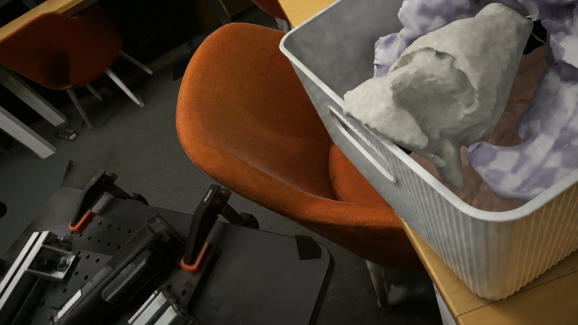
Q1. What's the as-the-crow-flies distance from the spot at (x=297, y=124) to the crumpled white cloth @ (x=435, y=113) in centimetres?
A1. 62.9 centimetres

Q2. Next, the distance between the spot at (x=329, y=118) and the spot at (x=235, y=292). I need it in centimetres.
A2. 21.8 centimetres

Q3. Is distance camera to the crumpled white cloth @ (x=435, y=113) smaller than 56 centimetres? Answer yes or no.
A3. Yes

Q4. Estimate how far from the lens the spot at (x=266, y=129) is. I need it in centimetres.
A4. 76.3 centimetres

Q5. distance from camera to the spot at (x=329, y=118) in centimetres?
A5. 37.7 centimetres

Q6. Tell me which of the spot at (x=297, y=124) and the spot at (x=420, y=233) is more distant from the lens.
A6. The spot at (x=297, y=124)

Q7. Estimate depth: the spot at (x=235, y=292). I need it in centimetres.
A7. 38.9 centimetres

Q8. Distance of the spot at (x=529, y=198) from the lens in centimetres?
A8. 23.2 centimetres

